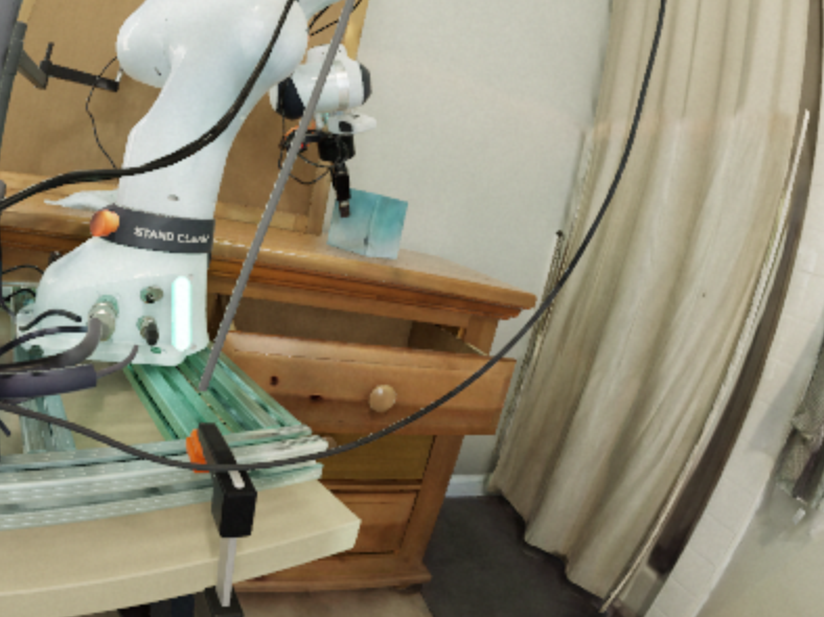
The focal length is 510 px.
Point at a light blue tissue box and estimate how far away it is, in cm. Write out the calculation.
Pixel: (373, 239)
Endpoints: (332, 216), (401, 231)
Span in pixels = sqrt((401 - 332)^2 + (231 - 216)^2) = 71 px
Actual span: about 15.0 cm
Depth = focal length * actual span / span in pixels = 510 * 15.0 / 71 = 107.7 cm
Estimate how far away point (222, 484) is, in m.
0.267
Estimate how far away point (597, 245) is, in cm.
146.3
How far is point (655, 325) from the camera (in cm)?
122.2
